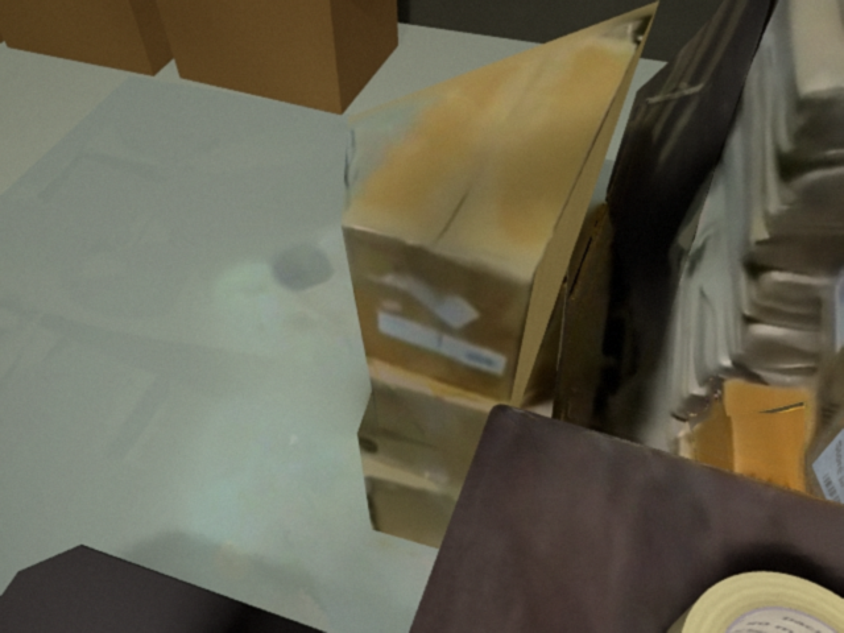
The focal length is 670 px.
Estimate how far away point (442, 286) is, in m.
0.710
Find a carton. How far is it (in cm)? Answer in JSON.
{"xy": [423, 212], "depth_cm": 70.8}
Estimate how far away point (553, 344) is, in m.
1.084
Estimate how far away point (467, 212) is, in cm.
70.6
